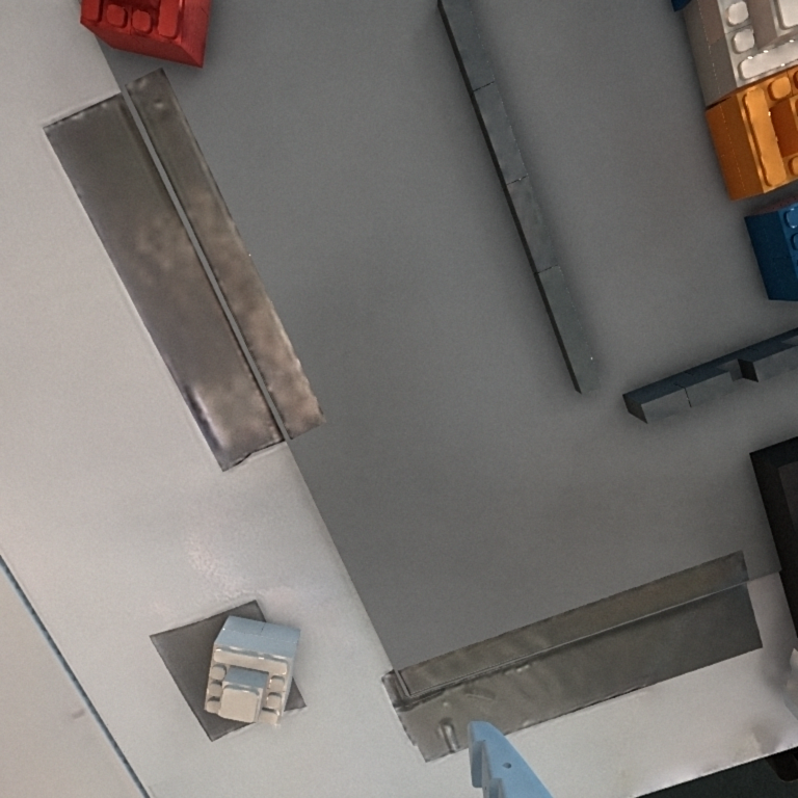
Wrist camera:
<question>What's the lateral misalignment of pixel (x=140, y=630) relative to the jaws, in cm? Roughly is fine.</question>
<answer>11cm left</answer>
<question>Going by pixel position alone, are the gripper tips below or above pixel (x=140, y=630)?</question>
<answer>below</answer>
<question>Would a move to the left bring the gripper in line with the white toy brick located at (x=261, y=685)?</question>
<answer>yes</answer>
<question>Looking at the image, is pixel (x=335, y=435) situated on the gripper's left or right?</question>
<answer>left</answer>
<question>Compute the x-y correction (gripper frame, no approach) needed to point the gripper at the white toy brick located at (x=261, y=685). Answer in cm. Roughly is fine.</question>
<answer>5cm left and 6cm down</answer>
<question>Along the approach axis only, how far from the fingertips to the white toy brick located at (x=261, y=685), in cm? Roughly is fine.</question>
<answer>roughly 8cm</answer>
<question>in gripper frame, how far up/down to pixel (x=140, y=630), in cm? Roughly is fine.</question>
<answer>5cm down</answer>
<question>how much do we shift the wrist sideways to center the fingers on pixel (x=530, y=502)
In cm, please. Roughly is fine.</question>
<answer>5cm right</answer>
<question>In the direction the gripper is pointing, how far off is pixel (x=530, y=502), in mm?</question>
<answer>roughly 105mm</answer>
